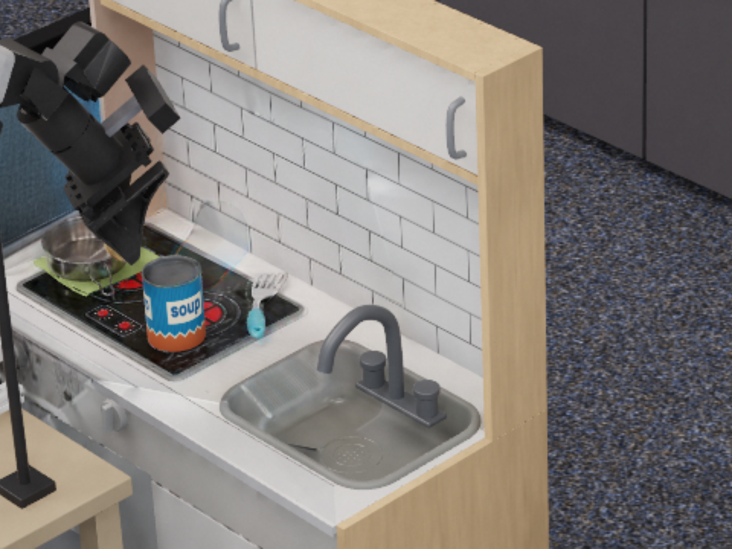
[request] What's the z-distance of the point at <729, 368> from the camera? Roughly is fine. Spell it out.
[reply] Four hundred seventeen centimetres
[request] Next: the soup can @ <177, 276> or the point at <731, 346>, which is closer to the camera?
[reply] The soup can @ <177, 276>
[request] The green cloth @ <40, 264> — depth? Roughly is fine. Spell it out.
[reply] Three hundred forty-four centimetres
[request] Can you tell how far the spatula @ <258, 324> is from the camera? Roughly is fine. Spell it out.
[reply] Three hundred thirty-one centimetres
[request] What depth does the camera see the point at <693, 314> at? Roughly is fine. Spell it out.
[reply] Four hundred twenty-nine centimetres
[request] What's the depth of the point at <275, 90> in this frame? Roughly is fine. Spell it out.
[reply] Three hundred thirty centimetres
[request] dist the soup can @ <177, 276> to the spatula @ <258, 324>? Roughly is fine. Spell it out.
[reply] Eleven centimetres
